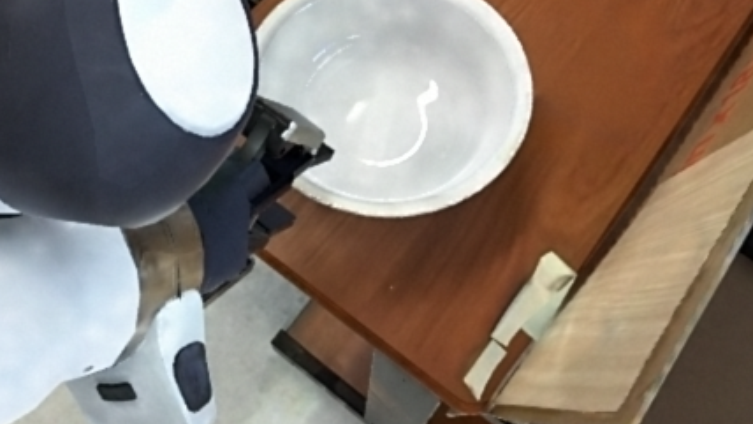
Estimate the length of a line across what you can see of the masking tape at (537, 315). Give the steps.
True size ≈ 11.6 cm
Edge pixels: (475, 396), (564, 262)
Apparent size = √((564 - 475)² + (396 - 262)²) = 161 px
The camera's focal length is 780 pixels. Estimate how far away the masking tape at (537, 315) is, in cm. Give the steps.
Distance from the camera = focal length × true size / apparent size = 780 × 11.6 / 161 = 56.2 cm
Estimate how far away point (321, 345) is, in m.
1.22
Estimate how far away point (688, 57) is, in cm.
62.9
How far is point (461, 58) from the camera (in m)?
0.61
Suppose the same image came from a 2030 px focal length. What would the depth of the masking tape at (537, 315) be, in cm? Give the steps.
Distance from the camera = focal length × true size / apparent size = 2030 × 11.6 / 161 = 146.3 cm
